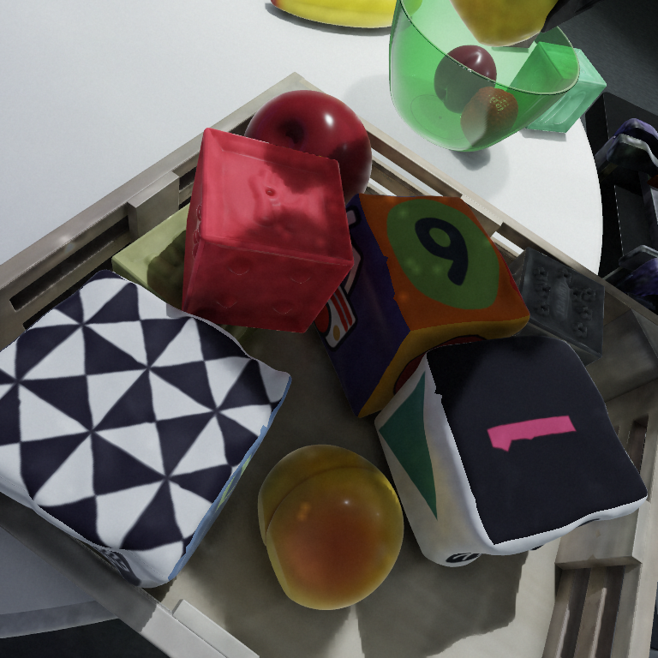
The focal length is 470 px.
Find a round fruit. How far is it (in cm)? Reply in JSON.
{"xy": [354, 539], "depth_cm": 16.5}
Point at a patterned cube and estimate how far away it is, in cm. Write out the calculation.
Pixel: (128, 414)
Endpoints: (9, 343), (231, 493)
Size in pixels = sqrt((231 - 9)^2 + (493 - 343)^2) = 268 px
Real size ≈ 8.2 cm
Depth = focal length * real size / size in pixels = 470 * 8.2 / 268 = 14.4 cm
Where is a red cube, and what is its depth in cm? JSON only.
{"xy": [287, 236], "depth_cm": 16.6}
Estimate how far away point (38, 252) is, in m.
0.194
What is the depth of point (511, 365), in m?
0.197
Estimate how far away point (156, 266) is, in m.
0.203
